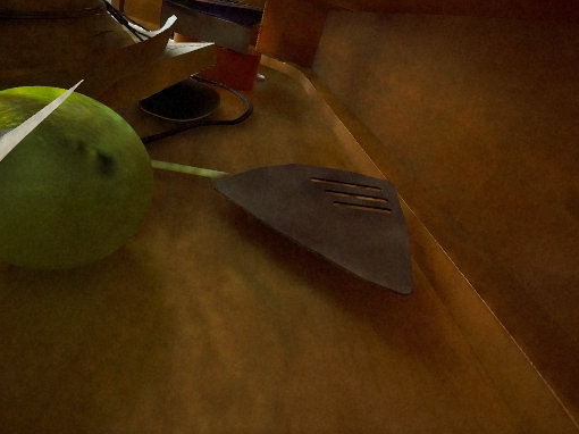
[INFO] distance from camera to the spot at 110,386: 3.9 in
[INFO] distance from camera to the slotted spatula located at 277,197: 7.5 in
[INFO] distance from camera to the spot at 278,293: 6.0 in
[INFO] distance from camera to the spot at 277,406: 4.2 in
